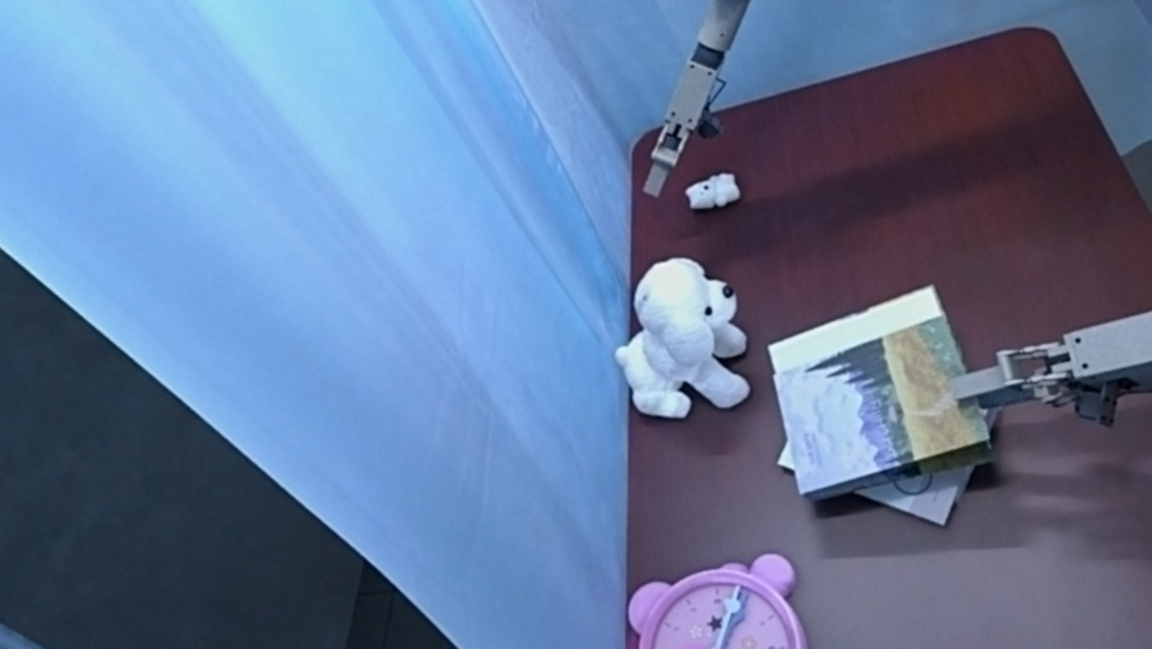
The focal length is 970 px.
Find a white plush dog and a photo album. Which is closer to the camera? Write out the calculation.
White plush dog: pixel (660, 367), depth ~ 117.4 cm
Photo album: pixel (884, 363), depth ~ 100.9 cm
Depths: 100.9 < 117.4
Answer: photo album
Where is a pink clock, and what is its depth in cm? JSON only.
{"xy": [708, 632], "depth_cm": 100.1}
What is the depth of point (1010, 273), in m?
1.144
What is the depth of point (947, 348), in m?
0.975
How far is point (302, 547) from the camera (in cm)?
204.8
